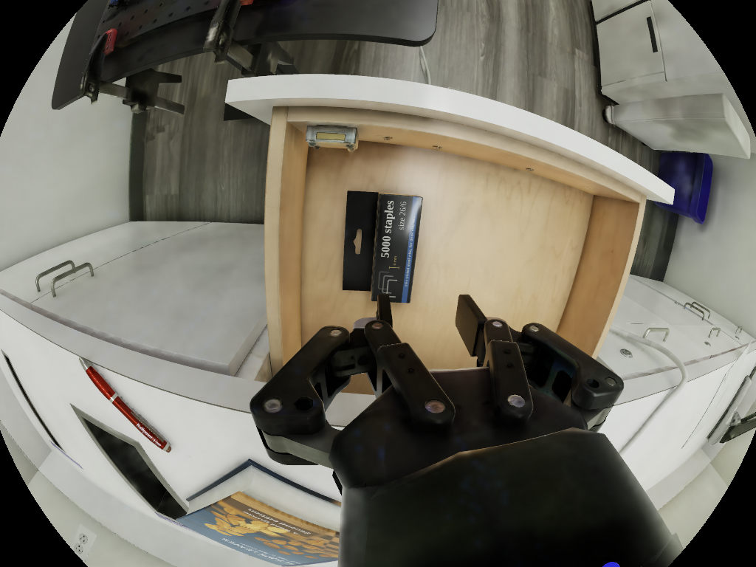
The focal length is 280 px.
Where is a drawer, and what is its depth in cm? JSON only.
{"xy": [688, 331], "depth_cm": 39.3}
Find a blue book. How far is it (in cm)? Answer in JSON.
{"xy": [243, 510], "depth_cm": 17.4}
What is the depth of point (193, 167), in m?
0.879
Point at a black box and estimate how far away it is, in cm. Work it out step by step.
Position in the image: (391, 272)
Opposite edges: (344, 244), (417, 249)
Span in pixels = √((417 − 344)² + (249 − 244)²) = 73 px
Physical span ≈ 7.7 cm
Depth = focal length × physical span ÷ span in pixels = 280 × 7.7 ÷ 73 = 29.5 cm
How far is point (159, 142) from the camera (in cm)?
82.2
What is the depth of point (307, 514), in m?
0.194
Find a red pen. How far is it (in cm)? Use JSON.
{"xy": [152, 438], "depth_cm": 18.5}
